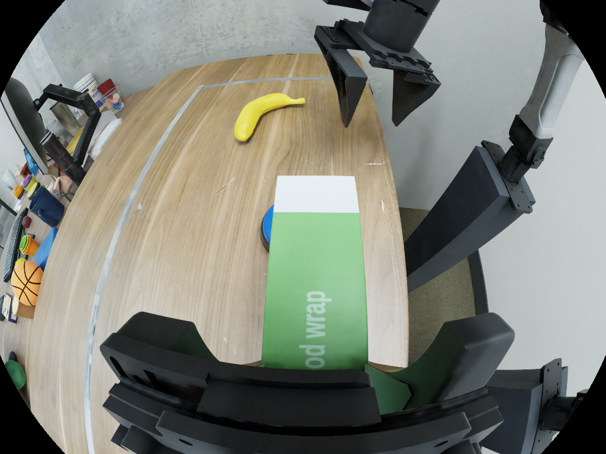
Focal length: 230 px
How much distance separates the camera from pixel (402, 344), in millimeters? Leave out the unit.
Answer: 222
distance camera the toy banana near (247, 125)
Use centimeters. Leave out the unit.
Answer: 36.3
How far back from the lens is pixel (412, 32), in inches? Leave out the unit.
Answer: 5.5
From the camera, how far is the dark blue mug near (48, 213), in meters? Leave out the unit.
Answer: 0.335
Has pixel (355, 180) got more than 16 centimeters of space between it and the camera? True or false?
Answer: true
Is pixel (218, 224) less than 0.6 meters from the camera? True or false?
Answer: true
